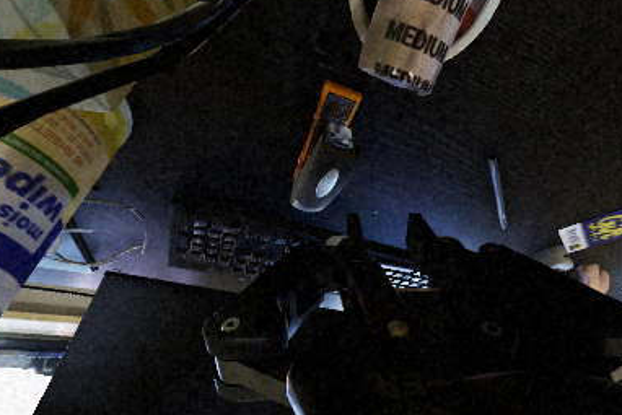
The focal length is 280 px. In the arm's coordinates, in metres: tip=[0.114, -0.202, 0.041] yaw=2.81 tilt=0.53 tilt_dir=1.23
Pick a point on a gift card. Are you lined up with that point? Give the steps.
Gift card: at (588, 230)
Spot straight below the gripper: (366, 103)
Offset right in the image ~ 0.359 m
Offset up in the image ~ -0.202 m
Image right, in the arm's axes = (cos(yaw), sin(yaw)) = (cos(2.81), sin(2.81)) = (-0.946, 0.326)
Image up, in the arm's axes = (-sin(yaw), cos(yaw)) = (-0.326, -0.946)
Move = offset right * image right + offset up * image up = 0.359 * (-0.946, 0.326) + (-0.202) * (-0.326, -0.946) = (-0.274, 0.308) m
New position = tip + move = (0.114, -0.202) + (-0.274, 0.308) = (-0.160, 0.106) m
Distance to move = sqrt((-0.274)**2 + 0.308**2) = 0.412 m
Lined up (within 0.02 m)? 0.412 >= 0.02, so no
